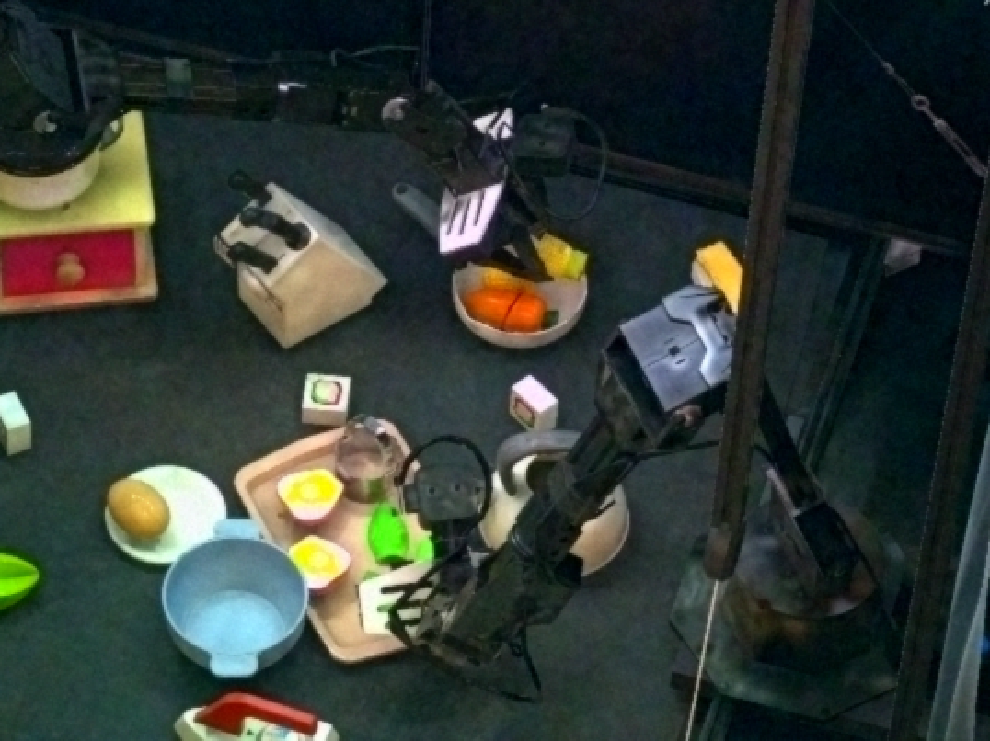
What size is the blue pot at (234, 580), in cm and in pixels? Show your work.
Actual size ≈ 12.3 cm
Edges: (184, 653), (285, 551)
Size in the image = √((285 - 184)² + (653 - 551)²) = 144 px
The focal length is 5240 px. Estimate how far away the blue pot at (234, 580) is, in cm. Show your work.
Distance = focal length · actual size / size in the image = 5240 · 12.3 / 144 = 447.6 cm
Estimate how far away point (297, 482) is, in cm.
435.7
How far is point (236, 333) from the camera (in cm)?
448.6
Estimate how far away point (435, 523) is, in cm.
417.4
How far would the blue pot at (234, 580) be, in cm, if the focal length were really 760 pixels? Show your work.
Distance = focal length · actual size / size in the image = 760 · 12.3 / 144 = 64.9 cm
